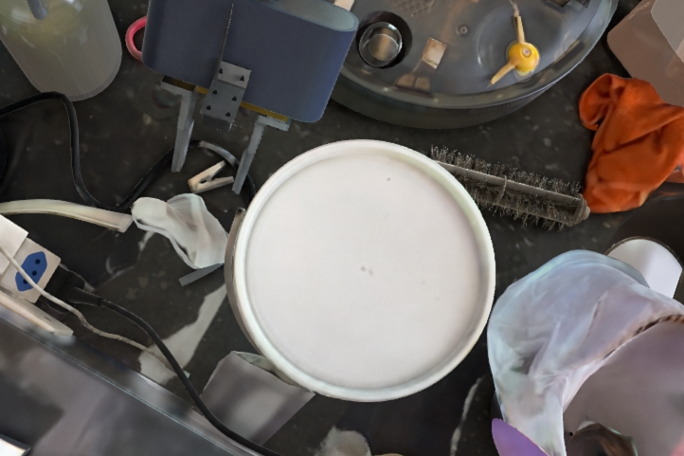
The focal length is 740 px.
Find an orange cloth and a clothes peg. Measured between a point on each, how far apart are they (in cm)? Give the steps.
Orange cloth: at (629, 173), depth ≈ 69.4 cm
Clothes peg: at (197, 181), depth ≈ 69.3 cm
Offset across the image ≈ 40.5 cm
Depth offset = 69.4 - 69.3 = 0.1 cm
Straight-line distance = √(offset across the image² + depth offset²) = √(40.5² + 0.1²) = 40.5 cm
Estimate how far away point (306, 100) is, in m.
0.588
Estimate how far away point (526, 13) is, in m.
0.653
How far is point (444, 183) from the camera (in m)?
0.534
